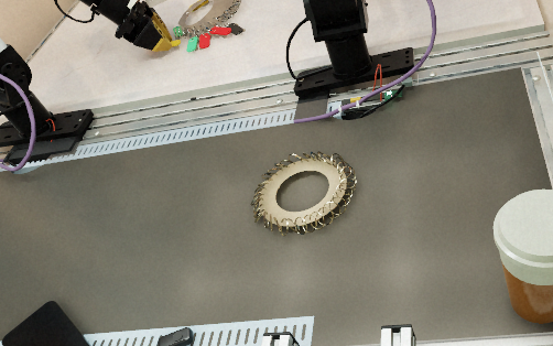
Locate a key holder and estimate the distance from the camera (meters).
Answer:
(266, 207), 0.678 meters

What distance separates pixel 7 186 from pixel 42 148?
90 millimetres

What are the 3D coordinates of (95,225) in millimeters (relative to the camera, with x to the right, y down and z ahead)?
(-263, 83, 802)

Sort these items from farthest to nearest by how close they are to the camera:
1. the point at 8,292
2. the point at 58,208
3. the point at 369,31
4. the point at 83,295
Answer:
the point at 369,31
the point at 58,208
the point at 8,292
the point at 83,295

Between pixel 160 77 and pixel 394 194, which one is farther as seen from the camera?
pixel 160 77

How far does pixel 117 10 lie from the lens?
1071mm

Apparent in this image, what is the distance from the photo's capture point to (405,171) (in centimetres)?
64.5

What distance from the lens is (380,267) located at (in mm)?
552

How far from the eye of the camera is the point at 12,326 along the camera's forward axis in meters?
0.709

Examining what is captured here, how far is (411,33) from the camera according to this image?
87.5 cm

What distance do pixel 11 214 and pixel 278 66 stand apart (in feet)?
1.670

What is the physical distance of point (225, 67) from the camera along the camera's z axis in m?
1.012

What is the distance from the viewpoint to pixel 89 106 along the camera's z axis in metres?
1.083

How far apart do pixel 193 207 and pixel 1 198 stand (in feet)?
1.299

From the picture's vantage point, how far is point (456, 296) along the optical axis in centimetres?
48.7

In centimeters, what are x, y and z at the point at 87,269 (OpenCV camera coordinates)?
(-25.4, 13.8, 73.7)

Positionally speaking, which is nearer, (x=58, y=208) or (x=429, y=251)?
(x=429, y=251)

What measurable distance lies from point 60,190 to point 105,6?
380 millimetres
